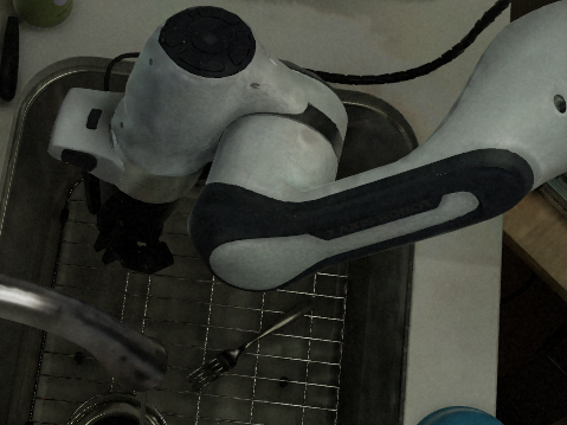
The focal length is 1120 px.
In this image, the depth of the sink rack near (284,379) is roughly 1.30 metres.
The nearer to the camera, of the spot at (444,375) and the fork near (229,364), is the spot at (444,375).
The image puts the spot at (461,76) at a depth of 1.21 metres.
